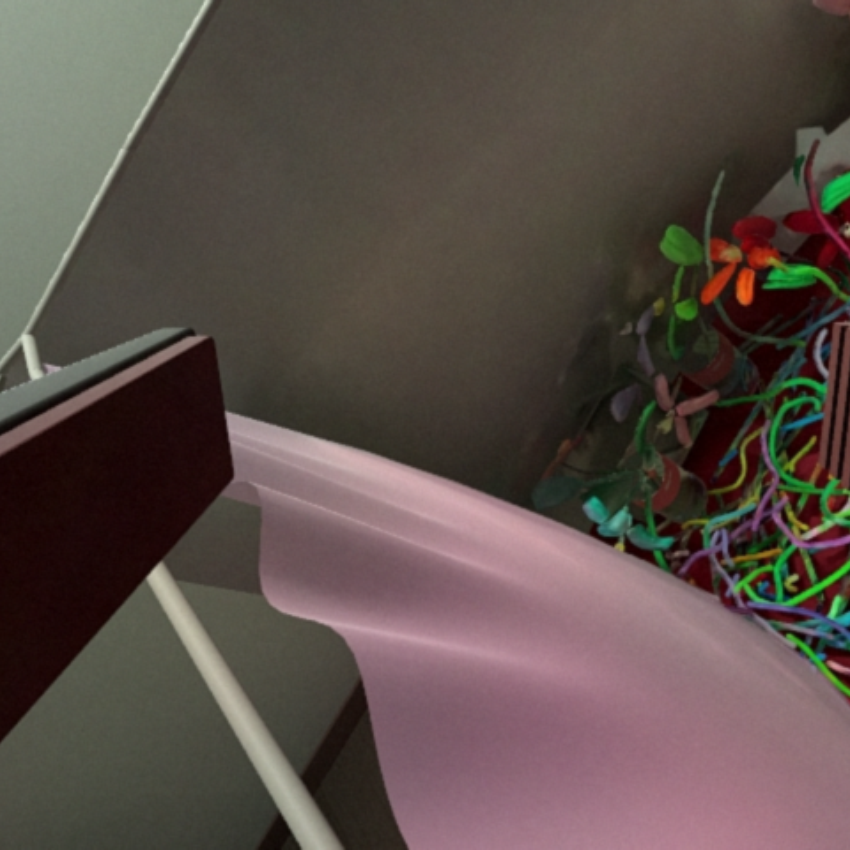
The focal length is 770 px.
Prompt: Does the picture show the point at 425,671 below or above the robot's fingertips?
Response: The point at 425,671 appears below the robot's fingertips in the picture.

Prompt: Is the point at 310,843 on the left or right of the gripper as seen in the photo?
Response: For the point at 310,843, it's left.

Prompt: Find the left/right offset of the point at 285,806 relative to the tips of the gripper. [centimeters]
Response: It comes to 6.1 centimeters to the left.

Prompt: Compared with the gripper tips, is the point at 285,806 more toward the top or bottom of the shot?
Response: The point at 285,806 is nearer the bottom of the shot than the gripper tips.

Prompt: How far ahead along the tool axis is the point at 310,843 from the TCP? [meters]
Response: About 0.026 meters.

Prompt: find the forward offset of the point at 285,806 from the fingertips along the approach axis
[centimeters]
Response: 3.7 centimeters more.

